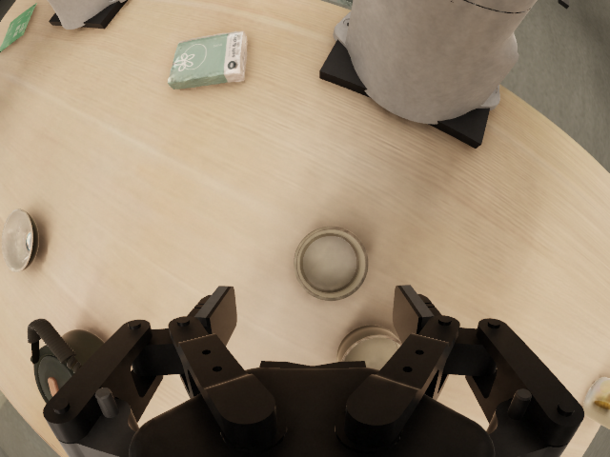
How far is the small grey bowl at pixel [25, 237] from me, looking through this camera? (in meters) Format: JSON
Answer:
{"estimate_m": 0.275}
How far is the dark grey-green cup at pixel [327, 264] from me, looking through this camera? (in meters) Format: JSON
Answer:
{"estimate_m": 0.259}
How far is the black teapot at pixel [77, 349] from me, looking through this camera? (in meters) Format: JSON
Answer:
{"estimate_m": 0.216}
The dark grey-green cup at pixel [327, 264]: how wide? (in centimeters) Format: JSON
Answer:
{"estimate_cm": 5.7}
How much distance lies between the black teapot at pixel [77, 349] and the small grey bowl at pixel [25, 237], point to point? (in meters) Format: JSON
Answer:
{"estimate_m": 0.186}
